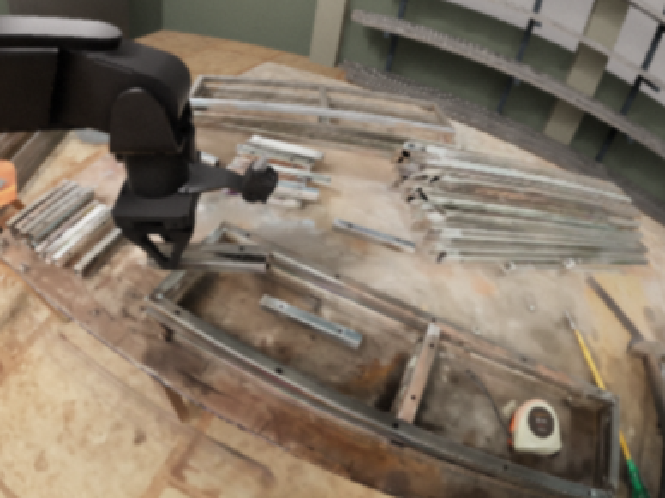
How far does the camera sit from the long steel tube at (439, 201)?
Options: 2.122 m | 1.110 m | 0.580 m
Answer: 0.580 m
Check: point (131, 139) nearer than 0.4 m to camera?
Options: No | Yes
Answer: Yes
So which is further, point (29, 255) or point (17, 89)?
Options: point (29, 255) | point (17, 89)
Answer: point (29, 255)
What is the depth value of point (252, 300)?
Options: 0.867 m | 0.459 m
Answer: 0.459 m
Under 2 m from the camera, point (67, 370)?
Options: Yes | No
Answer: Yes
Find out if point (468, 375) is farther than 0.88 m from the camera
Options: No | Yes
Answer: No
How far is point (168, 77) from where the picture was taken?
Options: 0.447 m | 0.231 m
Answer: 0.231 m
